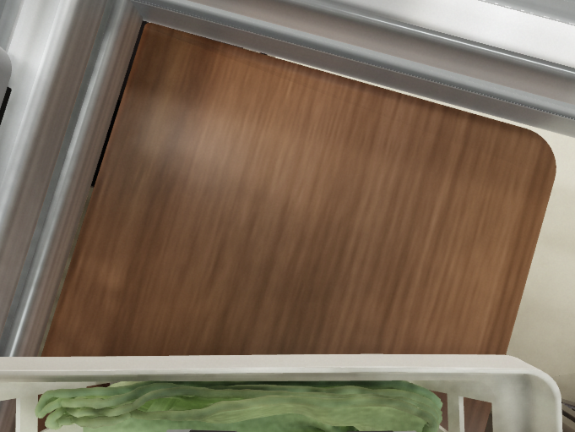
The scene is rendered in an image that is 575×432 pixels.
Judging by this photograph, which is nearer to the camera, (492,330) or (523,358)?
(492,330)

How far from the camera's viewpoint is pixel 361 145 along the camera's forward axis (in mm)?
148

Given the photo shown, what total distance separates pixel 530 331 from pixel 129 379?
0.928 feet

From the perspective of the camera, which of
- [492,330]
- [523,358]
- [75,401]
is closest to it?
[75,401]

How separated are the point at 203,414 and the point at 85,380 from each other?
1.19 inches

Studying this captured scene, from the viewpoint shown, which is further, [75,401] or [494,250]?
[494,250]

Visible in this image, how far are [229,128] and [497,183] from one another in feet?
0.350

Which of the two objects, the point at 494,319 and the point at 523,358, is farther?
the point at 523,358

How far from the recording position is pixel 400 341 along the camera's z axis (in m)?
0.142

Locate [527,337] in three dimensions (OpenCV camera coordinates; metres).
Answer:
(0.173, 0.088, 0.269)

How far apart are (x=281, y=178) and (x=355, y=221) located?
33 millimetres

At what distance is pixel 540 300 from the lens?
271 millimetres

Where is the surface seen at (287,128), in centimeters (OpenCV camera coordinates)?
(0.0, -3.4, 14.8)

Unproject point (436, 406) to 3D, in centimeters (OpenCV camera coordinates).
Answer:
(3.7, 4.7, 9.3)

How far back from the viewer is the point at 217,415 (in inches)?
3.57

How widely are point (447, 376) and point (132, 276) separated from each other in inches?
4.52

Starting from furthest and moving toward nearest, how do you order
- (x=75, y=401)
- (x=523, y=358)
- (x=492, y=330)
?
1. (x=523, y=358)
2. (x=492, y=330)
3. (x=75, y=401)

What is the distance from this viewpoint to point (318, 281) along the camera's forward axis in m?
0.144

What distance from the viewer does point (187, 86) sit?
15.0cm

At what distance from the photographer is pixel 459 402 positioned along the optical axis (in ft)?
0.341

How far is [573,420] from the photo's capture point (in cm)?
21.9

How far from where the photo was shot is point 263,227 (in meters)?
0.146

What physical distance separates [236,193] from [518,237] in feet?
0.360
